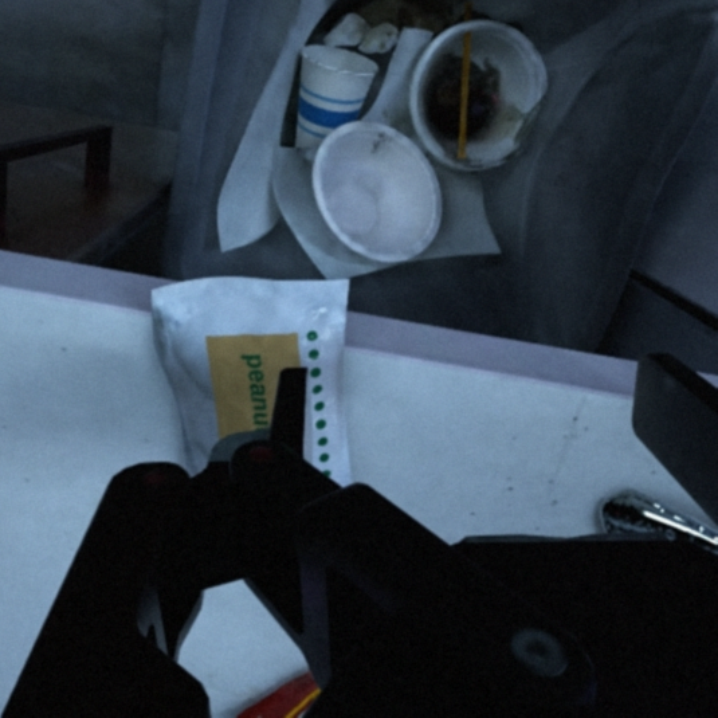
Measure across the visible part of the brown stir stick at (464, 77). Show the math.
Real span ≈ 13.1 cm
Edges: (461, 158), (467, 32)
Span in the image = sqrt((467 - 461)^2 + (158 - 32)^2) = 126 px
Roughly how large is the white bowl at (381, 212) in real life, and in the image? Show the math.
Real span ≈ 15.4 cm
Edges: (324, 139), (429, 244)
Span in the image = sqrt((429 - 324)^2 + (244 - 139)^2) = 148 px
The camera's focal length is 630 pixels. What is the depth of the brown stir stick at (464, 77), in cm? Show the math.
Distance = focal length * real span / span in the image = 630 * 13.1 / 126 = 65.5 cm
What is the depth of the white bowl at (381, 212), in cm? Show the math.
Distance = focal length * real span / span in the image = 630 * 15.4 / 148 = 65.6 cm
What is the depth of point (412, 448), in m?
0.237
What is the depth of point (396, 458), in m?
0.238
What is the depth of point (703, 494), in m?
0.128
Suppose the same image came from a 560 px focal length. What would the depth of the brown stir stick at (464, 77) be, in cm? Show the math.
Distance = focal length * real span / span in the image = 560 * 13.1 / 126 = 58.2 cm
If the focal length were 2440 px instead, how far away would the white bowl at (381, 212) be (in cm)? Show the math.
Distance = focal length * real span / span in the image = 2440 * 15.4 / 148 = 253.9 cm
